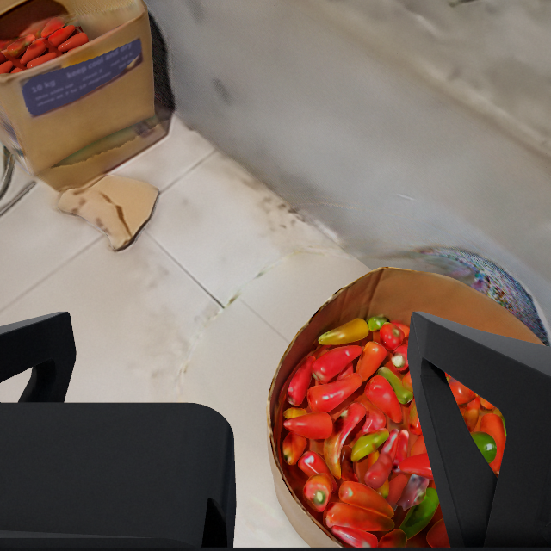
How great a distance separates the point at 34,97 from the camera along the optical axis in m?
1.008

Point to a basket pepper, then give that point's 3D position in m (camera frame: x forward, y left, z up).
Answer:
(334, 448), at (0.804, -0.079, -0.233)

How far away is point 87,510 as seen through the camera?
0.208 ft

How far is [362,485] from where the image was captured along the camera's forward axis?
2.600 feet

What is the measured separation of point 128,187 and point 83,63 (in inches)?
10.64

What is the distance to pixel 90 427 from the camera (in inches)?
2.98

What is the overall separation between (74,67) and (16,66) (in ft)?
0.990

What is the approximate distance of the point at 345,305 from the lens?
0.858 meters

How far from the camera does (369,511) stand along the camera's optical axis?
77.3 cm

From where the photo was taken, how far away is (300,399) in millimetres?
825

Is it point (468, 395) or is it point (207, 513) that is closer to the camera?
point (207, 513)

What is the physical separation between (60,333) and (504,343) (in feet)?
0.342

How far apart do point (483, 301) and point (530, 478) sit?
75.5 centimetres

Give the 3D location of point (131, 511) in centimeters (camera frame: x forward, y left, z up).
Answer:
(6.2, 1.5, -2.5)

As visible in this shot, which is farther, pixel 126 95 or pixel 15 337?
pixel 126 95

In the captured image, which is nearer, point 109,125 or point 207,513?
point 207,513

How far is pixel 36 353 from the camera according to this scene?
0.446 feet

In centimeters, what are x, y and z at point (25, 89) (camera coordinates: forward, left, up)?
(98.2, 41.0, 30.4)
